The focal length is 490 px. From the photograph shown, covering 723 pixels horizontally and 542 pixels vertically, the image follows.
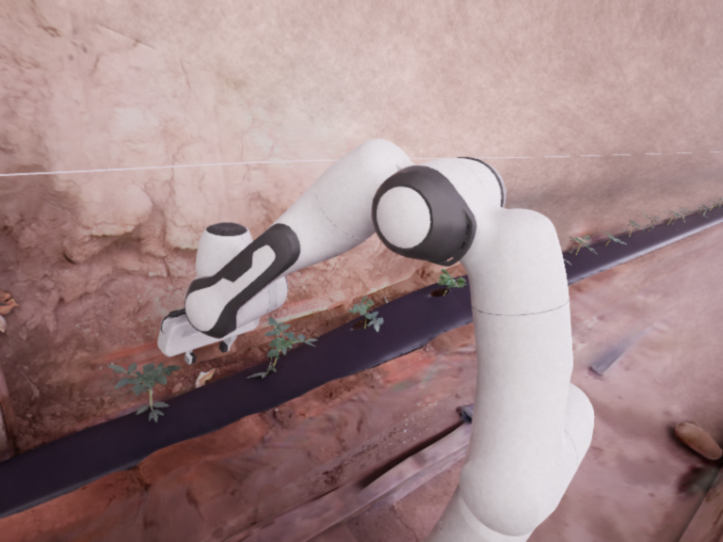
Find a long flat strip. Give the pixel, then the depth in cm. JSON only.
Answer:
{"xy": [440, 444], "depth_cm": 116.5}

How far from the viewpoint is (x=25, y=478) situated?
0.76 meters

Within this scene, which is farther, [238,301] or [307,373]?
[307,373]

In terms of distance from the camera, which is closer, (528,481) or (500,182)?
(528,481)

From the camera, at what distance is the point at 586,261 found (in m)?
2.12

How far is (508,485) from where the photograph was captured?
1.696 feet

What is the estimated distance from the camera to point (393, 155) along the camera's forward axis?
0.62 metres

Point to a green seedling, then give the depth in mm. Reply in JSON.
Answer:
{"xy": [159, 378], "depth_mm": 872}

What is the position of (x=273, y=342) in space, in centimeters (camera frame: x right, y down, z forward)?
(-18.4, 15.1, 103.0)

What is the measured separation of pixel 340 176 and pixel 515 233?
232mm

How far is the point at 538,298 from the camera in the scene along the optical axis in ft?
1.73

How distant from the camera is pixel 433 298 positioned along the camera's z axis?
1477 mm

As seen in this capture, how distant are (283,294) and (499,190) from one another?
40.6 centimetres

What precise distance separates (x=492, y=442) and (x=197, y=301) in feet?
1.52

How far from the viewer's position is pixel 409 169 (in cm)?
53.2

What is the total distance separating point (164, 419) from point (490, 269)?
0.68 meters

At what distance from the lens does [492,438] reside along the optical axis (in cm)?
54.9

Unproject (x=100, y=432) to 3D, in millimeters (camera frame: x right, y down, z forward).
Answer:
(-452, 279, 851)

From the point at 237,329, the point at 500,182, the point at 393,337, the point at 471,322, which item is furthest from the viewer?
the point at 471,322

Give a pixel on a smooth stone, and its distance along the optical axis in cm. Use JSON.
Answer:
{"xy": [709, 446], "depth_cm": 139.9}
